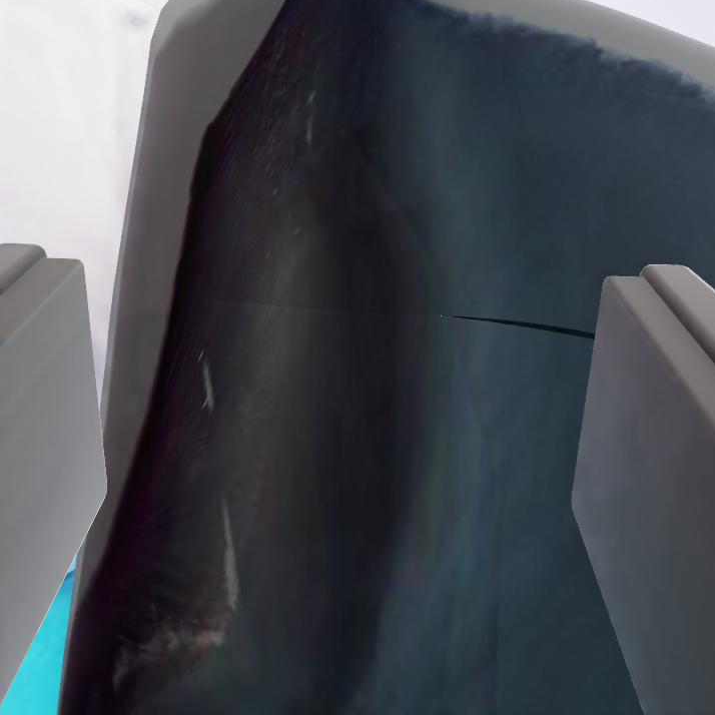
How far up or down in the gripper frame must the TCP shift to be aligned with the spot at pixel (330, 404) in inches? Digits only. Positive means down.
1.5

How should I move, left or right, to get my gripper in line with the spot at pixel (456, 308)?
right

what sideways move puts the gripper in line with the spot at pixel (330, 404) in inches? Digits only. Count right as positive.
-0.2

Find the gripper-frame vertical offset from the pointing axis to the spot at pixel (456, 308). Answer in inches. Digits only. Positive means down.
1.0

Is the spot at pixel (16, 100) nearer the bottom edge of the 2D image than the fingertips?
no

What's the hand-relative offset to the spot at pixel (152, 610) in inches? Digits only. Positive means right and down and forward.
(-1.3, 2.3, 1.6)

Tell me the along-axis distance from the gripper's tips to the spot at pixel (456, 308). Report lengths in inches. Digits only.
3.2

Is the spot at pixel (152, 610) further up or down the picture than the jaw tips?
down

